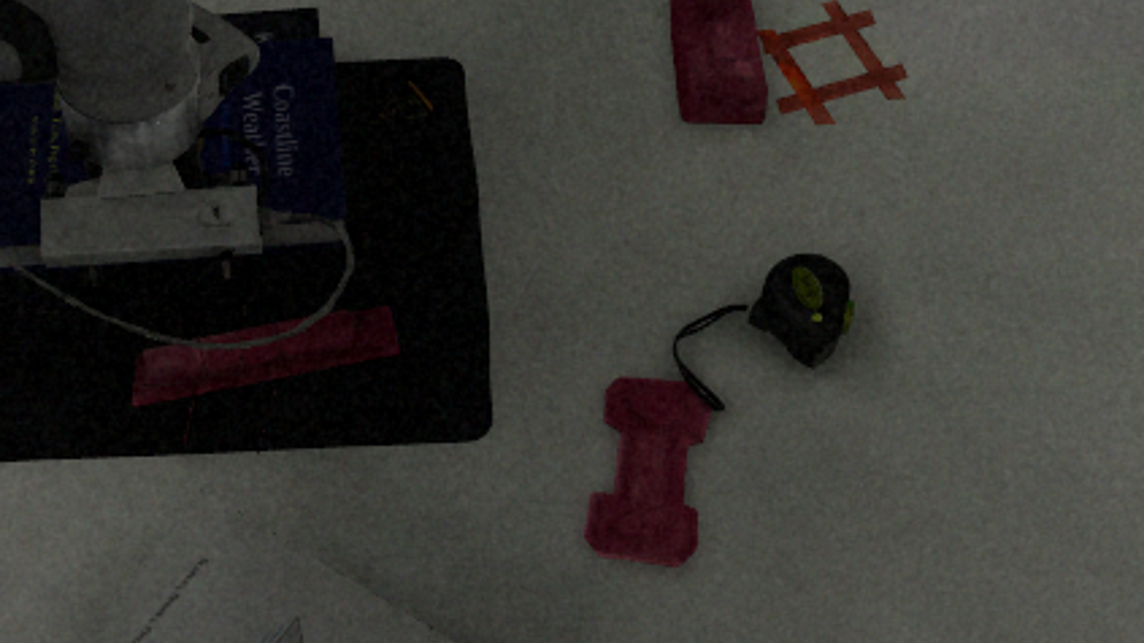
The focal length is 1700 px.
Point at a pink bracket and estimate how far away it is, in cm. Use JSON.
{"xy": [709, 49], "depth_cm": 140.9}
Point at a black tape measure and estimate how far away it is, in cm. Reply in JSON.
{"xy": [820, 312], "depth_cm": 122.1}
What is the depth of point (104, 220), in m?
1.03
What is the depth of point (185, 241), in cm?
103.1
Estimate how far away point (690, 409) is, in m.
1.21
